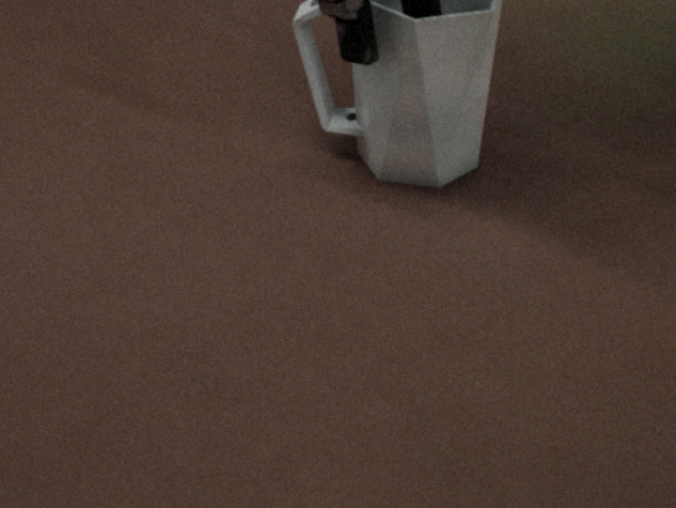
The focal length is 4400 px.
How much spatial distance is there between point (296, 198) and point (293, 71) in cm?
14.7

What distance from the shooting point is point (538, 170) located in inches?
93.07

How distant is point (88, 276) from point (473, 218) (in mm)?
213

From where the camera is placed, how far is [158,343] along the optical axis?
219.0 centimetres

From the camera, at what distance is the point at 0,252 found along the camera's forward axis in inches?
89.06

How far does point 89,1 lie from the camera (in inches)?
99.15

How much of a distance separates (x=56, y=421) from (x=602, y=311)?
0.30m

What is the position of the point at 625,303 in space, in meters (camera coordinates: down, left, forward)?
(0.025, -0.147, 2.244)

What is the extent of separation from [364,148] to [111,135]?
139 mm

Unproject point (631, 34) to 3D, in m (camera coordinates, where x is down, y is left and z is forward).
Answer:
(-0.125, -0.168, 2.510)

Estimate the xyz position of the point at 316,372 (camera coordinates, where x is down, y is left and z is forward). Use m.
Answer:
(0.059, 0.011, 2.172)

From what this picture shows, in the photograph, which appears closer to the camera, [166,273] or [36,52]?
[166,273]

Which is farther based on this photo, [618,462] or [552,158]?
[552,158]

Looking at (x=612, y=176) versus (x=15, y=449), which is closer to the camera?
(x=15, y=449)

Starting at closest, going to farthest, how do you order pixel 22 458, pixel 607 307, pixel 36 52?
pixel 22 458, pixel 607 307, pixel 36 52

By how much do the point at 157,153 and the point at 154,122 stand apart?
0.116ft

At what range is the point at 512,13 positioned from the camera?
2.53 m

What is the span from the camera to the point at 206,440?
2113mm

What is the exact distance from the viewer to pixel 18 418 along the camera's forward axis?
212.3 cm

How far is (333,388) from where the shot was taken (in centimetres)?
215.9

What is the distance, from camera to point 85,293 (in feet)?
7.32

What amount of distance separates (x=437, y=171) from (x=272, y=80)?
0.487 feet

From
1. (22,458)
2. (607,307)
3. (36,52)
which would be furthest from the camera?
(36,52)
